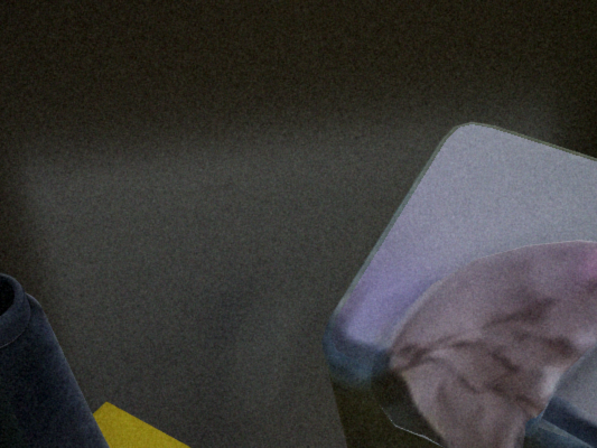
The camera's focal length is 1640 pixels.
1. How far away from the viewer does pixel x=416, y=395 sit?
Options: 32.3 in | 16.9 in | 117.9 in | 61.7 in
32.3 in
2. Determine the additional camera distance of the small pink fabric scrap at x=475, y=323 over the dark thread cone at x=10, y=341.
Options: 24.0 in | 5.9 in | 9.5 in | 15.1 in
5.9 in
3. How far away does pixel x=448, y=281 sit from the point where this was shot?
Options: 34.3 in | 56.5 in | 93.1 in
34.3 in
